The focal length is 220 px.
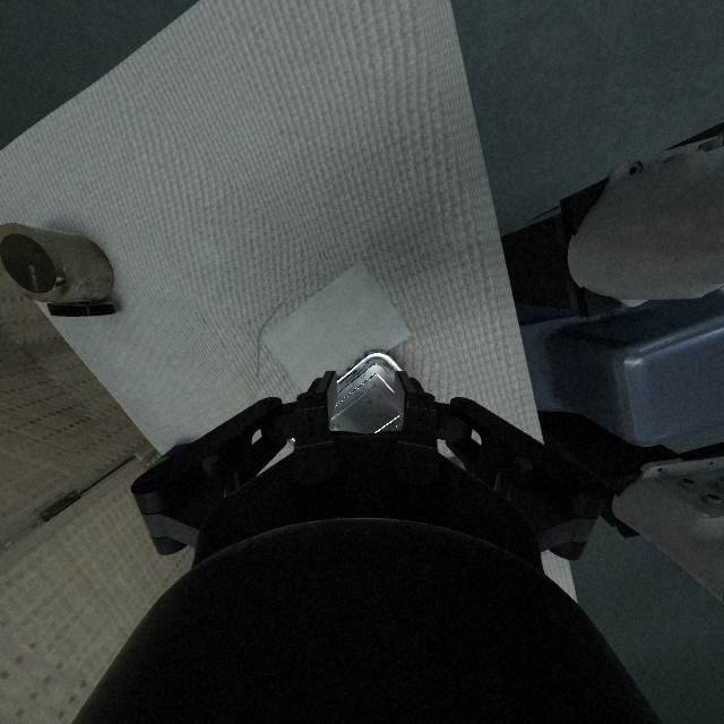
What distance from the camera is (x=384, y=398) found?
412 mm

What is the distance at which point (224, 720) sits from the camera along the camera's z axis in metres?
0.016

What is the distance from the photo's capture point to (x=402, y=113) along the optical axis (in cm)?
28.4

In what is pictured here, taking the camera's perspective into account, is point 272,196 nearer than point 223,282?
Yes

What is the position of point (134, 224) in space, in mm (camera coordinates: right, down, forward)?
(-349, -210, 344)

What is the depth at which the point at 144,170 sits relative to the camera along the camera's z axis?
1.050 feet

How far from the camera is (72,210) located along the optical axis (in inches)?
13.49

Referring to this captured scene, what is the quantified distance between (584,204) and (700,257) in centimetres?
14.3

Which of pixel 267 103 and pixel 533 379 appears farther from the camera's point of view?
pixel 533 379

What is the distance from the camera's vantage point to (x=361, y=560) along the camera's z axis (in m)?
0.024

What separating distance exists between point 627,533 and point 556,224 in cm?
63.0

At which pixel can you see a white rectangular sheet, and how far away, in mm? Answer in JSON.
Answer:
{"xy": [351, 321], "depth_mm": 371}

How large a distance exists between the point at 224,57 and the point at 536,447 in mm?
507

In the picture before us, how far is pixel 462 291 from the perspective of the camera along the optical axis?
1.138ft

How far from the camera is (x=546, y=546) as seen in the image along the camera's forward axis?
0.201 feet

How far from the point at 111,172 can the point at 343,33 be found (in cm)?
36.2

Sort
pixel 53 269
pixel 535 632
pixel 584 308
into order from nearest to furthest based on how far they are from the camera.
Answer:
pixel 535 632 < pixel 584 308 < pixel 53 269

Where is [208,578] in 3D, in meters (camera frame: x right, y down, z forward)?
(-0.018, 0.025, 0.026)
